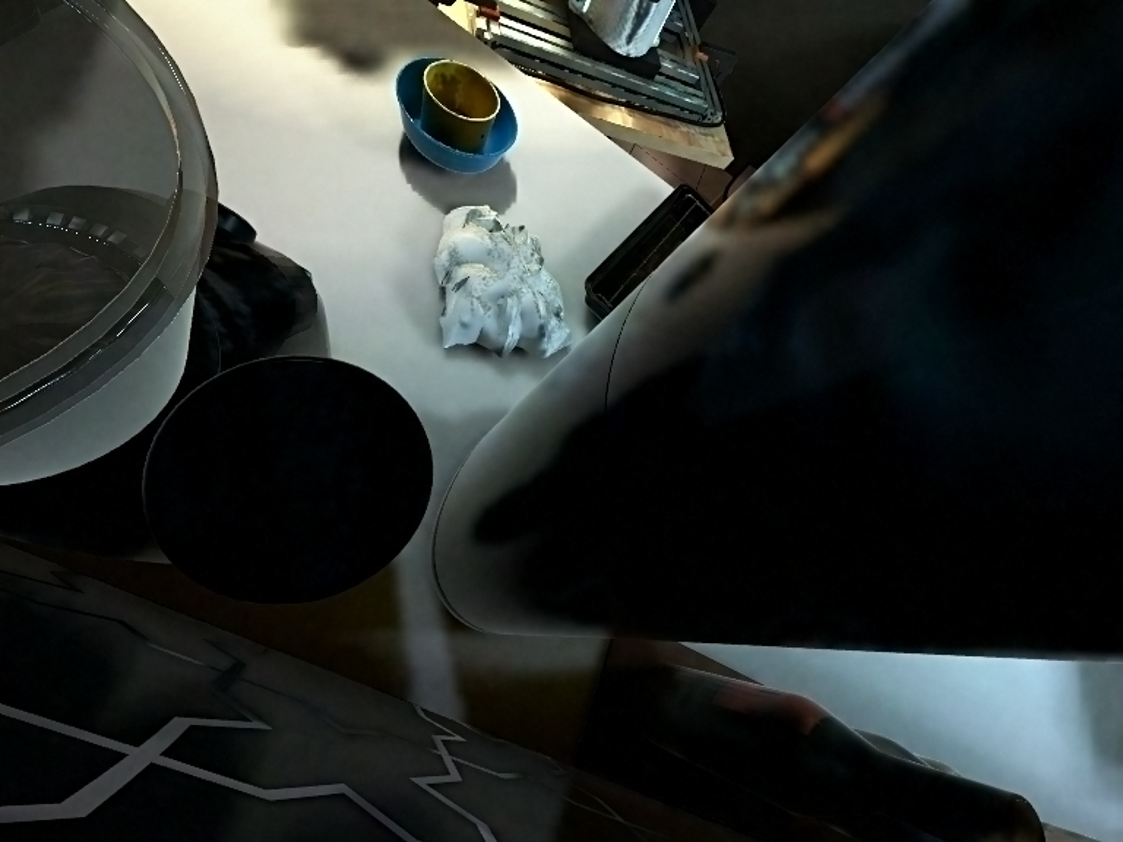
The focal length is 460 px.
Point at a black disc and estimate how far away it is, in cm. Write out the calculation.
Position in the image: (319, 488)
Edge pixels: (287, 355), (287, 604)
Apparent size = 604 − 355 = 249 px
Real size ≈ 8.7 cm
Distance from the camera = focal length × real size / apparent size = 460 × 8.7 / 249 = 16.1 cm
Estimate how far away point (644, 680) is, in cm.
37.6
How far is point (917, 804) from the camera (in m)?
0.204
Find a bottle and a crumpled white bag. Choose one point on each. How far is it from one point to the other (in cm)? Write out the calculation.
Bottle: at (813, 768), depth ≈ 24.1 cm
Crumpled white bag: at (528, 310), depth ≈ 41.1 cm
Offset in the image plane ≈ 32.1 cm
Depth offset = 41.1 − 24.1 = 17.0 cm
Distance = √(offset in the image plane² + depth offset²) = √(32.1² + 17.0²) = 36.3 cm
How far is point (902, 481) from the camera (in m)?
0.071
